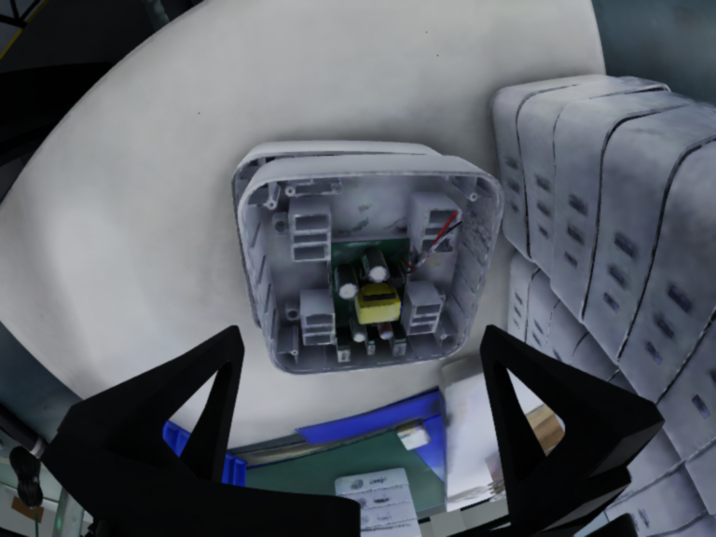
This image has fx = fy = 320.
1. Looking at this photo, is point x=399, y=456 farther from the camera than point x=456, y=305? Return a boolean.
true
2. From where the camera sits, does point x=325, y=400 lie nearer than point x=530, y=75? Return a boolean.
false
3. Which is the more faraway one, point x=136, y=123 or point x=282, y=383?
point x=282, y=383
